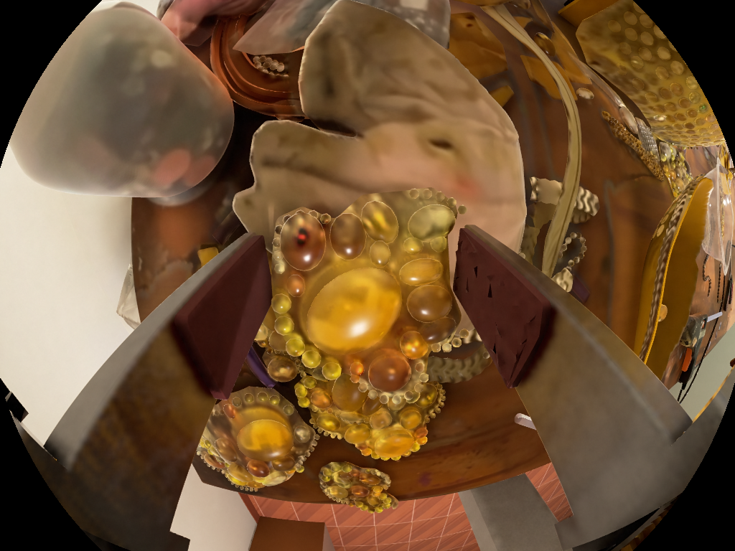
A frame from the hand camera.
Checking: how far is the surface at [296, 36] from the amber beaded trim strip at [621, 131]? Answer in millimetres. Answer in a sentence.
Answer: Going straight from the surface at [296, 36] to the amber beaded trim strip at [621, 131] covers 240 mm.
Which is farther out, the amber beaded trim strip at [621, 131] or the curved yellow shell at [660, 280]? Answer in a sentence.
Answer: Of the two, the amber beaded trim strip at [621, 131] and the curved yellow shell at [660, 280], the farther is the amber beaded trim strip.
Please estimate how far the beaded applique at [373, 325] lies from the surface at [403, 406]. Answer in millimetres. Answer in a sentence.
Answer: The actual distance between the beaded applique at [373, 325] and the surface at [403, 406] is close to 81 mm.
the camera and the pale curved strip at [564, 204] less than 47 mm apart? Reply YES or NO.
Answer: NO
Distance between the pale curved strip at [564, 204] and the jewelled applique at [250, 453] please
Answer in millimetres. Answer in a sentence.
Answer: The straight-line distance between the pale curved strip at [564, 204] and the jewelled applique at [250, 453] is 214 mm.
